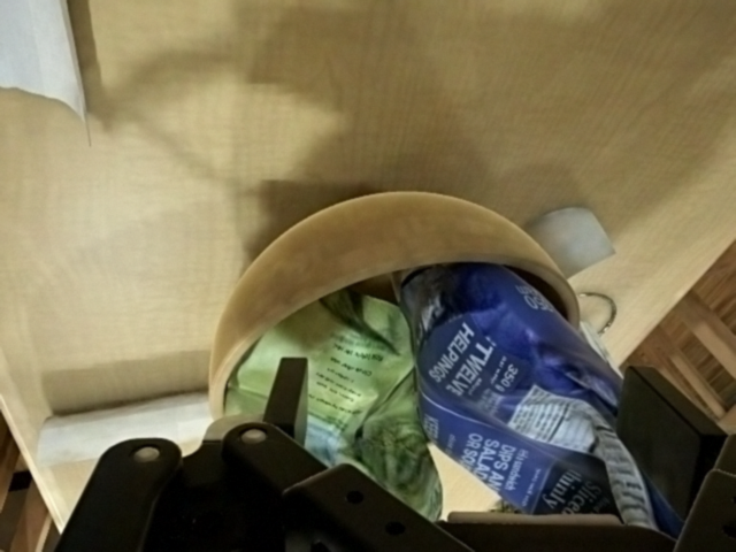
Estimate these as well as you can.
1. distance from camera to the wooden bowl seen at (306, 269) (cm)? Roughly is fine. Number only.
35
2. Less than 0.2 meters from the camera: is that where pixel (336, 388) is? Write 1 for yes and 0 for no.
0
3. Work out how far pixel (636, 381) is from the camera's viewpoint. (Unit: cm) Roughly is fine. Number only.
15
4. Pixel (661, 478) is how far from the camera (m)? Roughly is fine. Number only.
0.14
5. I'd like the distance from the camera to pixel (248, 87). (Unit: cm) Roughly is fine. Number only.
37
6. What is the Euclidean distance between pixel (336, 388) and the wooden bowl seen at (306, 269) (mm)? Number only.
116
